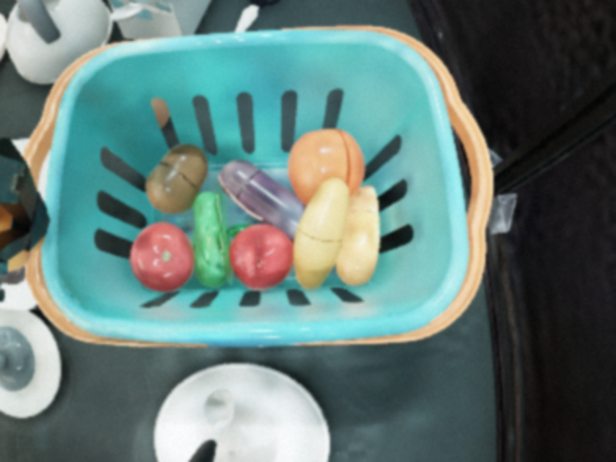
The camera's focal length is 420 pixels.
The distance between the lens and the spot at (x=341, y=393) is 31.8 cm.
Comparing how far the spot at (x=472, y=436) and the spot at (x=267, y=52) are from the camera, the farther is the spot at (x=472, y=436).
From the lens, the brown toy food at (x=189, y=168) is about 30.1 cm away.
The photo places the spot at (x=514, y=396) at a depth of 31.7 cm.
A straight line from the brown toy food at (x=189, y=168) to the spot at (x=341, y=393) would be 21.3 cm long.
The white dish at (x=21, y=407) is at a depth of 27.8 cm.
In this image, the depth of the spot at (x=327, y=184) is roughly 27.6 cm.
